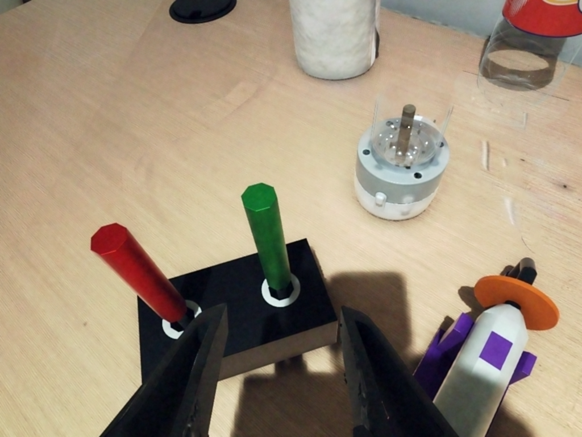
Input: The spot at (216, 229) closer than the spot at (195, 372)? (Y/N)
Output: N.
Input: Work out how far the clear bottle near (514, 81) is from the camera's viewpoint. (in metres)
Output: 0.284 m.
Input: Compared with the spot at (233, 227), is the spot at (522, 330) closer to the camera? (Y/N)
Output: Y.
Input: Let me know whether the spot at (86, 215) is farther from the camera than 0.5 m. (Y/N)
Output: N.
Input: Which is nearer to us in this shot, the spot at (198, 431) or the spot at (315, 80)?
Output: The spot at (198, 431).
Input: How much distance lies between the spot at (522, 330) and the clear bottle near (514, 81), point to point in metres?
Output: 0.211 m.
